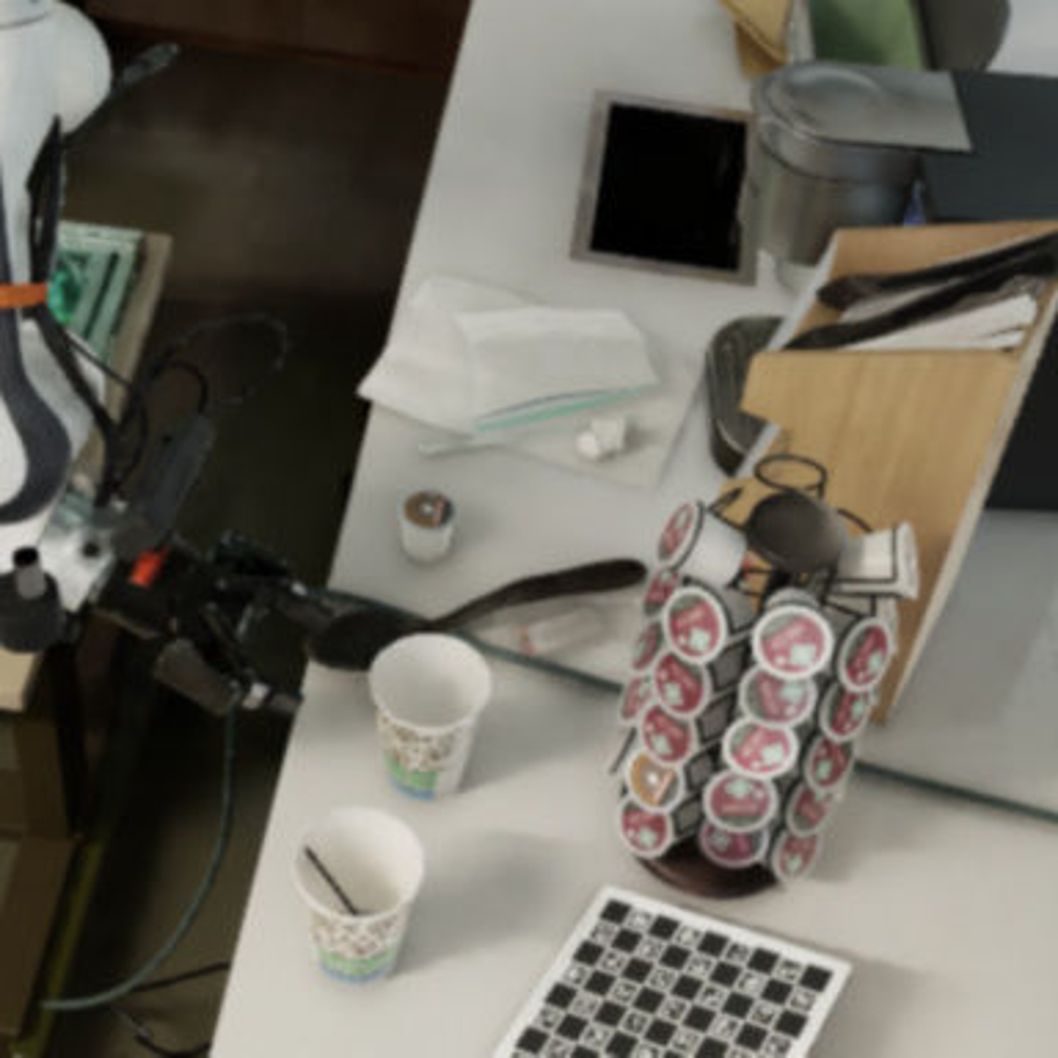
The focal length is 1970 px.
what length is the paper cup @ (417,709)

0.13 m

Of the two, the coffee pod carousel @ (786,546) and the black spoon @ (345,646), which one is farther back?

the black spoon

Is the paper cup @ (417,709) small enough across to fit a 0.05 m opening? (Y/N)

N

Measure the pod @ (690,632) to the paper cup @ (417,709), straight line.

0.32 m

What's the range from the camera to the white paper towels @ (431,392)?

1.78 m

Depth-wise, the pod @ (690,632) or the paper cup @ (417,709): which comes first?

the pod

